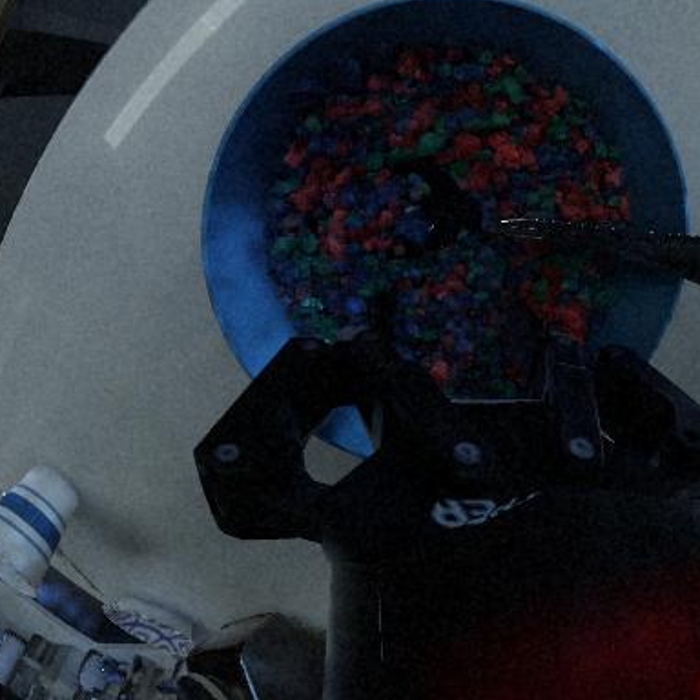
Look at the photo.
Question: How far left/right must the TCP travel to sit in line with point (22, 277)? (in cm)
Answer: left by 27.3

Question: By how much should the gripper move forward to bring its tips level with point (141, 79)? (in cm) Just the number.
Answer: 3.6

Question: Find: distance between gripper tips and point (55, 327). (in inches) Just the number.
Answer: 10.0

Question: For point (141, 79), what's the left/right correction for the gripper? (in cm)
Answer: left by 15.0

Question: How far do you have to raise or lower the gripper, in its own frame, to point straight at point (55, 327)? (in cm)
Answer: down by 2.8

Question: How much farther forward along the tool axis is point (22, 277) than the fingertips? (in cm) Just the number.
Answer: 3.7

